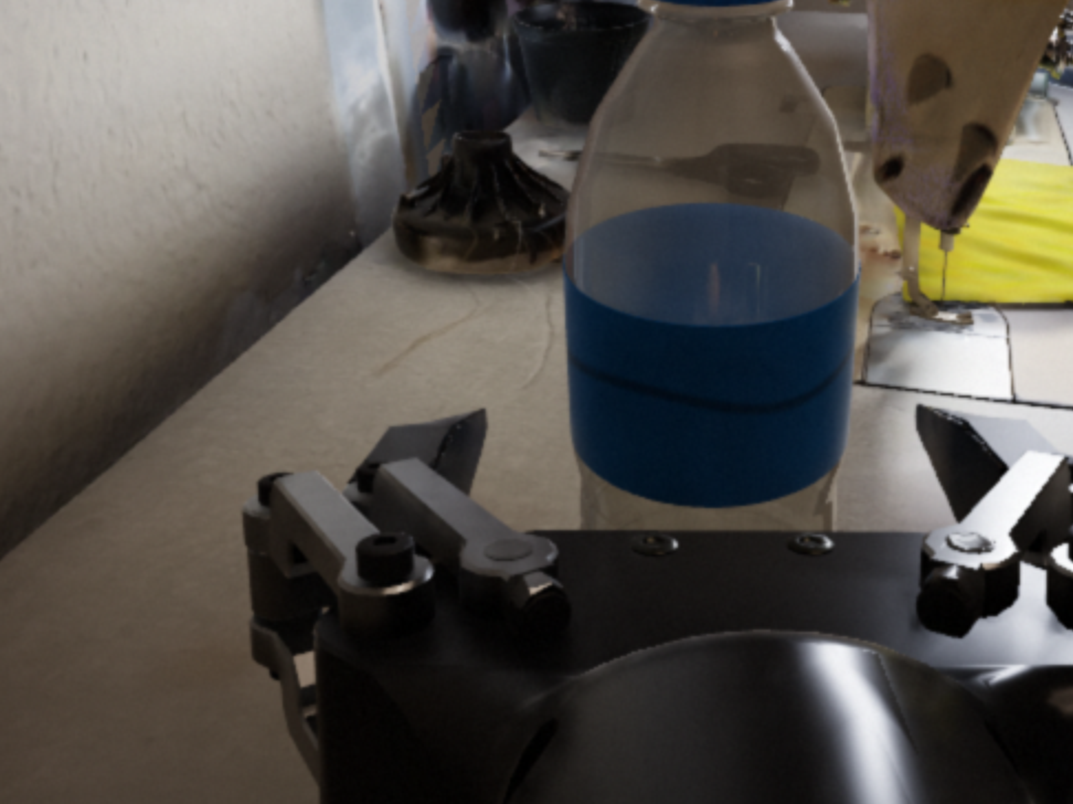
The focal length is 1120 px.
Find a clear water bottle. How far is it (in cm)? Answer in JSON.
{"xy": [725, 414], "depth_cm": 22.4}
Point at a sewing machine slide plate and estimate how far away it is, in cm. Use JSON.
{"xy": [963, 363], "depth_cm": 51.5}
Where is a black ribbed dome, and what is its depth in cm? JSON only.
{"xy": [449, 215], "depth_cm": 59.7}
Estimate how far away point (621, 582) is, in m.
0.13
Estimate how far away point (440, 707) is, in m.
0.11
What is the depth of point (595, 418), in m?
0.24
